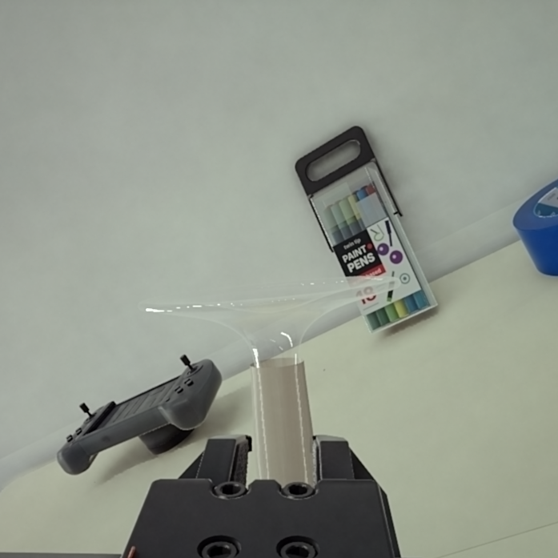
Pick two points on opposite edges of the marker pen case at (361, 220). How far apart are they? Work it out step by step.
True size: about 19.7 cm
Endpoints: (325, 142), (406, 319)
Size in pixels = sqrt((406 - 325)^2 + (319 - 142)^2) = 195 px
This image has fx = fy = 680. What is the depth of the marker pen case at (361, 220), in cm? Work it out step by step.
Distance from the camera = focal length * true size / size in pixels = 680 * 19.7 / 195 = 68.7 cm
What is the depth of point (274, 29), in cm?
66.4
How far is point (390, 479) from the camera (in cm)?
46.4
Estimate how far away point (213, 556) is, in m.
0.09
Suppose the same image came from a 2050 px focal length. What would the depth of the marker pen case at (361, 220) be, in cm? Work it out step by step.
Distance from the camera = focal length * true size / size in pixels = 2050 * 19.7 / 195 = 207.1 cm
